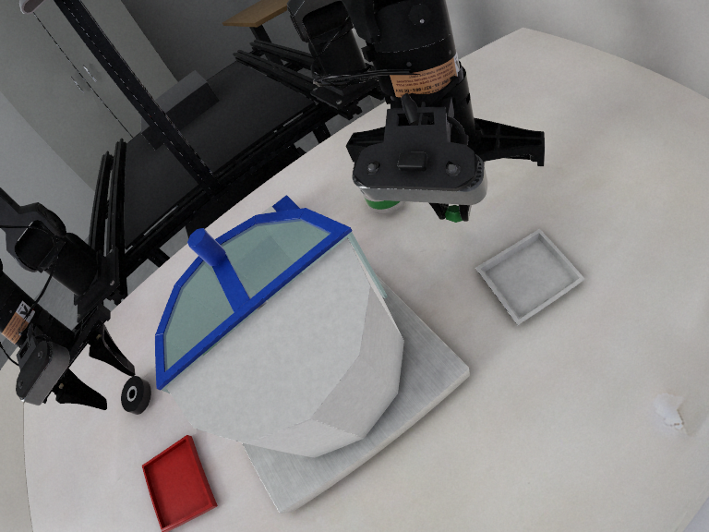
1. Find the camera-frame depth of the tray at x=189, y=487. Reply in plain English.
About 31.2 centimetres from the camera.
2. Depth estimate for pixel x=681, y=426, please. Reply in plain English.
Maybe 19.4 centimetres.
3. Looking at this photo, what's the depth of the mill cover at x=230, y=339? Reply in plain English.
Looks like 24.7 centimetres.
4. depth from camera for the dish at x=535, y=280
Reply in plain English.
I'd estimate 31.7 centimetres.
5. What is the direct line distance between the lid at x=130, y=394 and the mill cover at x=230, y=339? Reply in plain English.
~28.7 centimetres
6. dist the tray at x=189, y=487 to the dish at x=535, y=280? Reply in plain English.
It comes to 42.2 centimetres.
